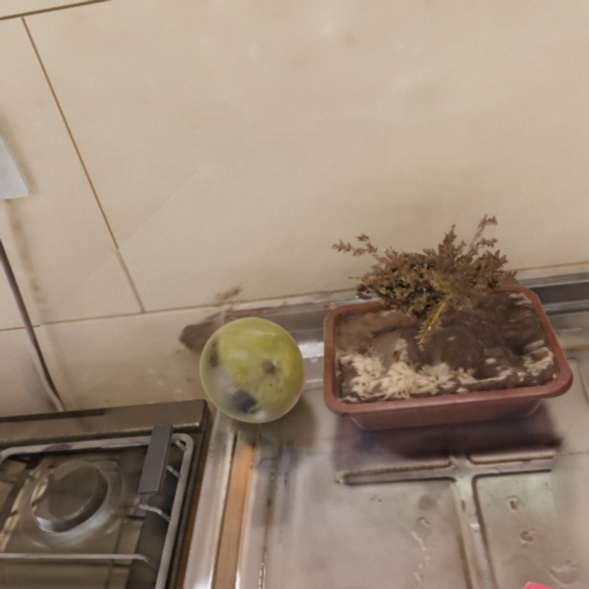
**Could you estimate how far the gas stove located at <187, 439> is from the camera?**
~71.0 centimetres.

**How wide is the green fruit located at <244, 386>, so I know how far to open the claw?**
~11.0 centimetres.

